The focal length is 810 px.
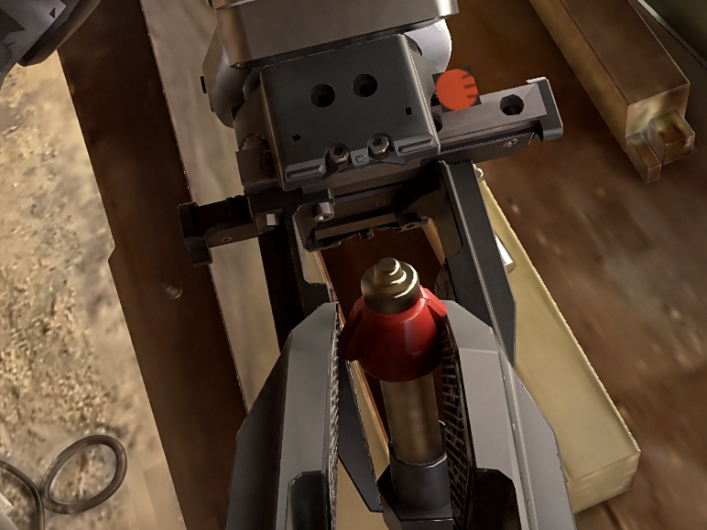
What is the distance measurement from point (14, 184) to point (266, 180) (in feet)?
5.725

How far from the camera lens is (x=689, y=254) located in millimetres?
406

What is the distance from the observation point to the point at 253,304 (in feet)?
1.352

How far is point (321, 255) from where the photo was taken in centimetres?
45.6

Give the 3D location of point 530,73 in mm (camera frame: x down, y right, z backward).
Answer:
(-115, 107, -486)

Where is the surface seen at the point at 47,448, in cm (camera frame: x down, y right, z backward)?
(32.2, -53.9, -142.6)

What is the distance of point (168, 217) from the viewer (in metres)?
0.495

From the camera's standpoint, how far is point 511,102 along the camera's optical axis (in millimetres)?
197

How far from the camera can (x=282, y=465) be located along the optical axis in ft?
0.384

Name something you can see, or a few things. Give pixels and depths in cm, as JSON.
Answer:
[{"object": "brown wooden bar", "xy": [610, 38], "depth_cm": 43.4}]

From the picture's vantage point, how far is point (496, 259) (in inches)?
7.70

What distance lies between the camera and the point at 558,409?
323mm

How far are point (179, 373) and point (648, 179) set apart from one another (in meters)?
0.272

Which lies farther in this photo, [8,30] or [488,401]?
[8,30]

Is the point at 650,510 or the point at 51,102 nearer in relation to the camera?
the point at 650,510

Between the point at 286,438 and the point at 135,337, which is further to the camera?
the point at 135,337

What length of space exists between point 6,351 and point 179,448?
1.275 metres

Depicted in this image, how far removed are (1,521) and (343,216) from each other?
0.171 metres
